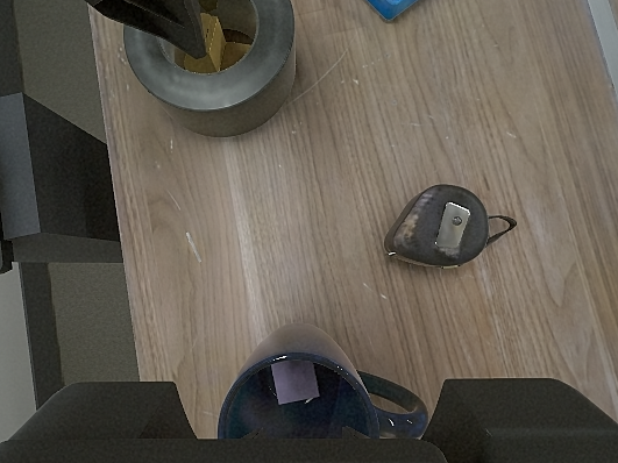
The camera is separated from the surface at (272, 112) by 26.3 centimetres.
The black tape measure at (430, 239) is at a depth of 22.6 centimetres.
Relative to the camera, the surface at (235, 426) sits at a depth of 16.2 centimetres.
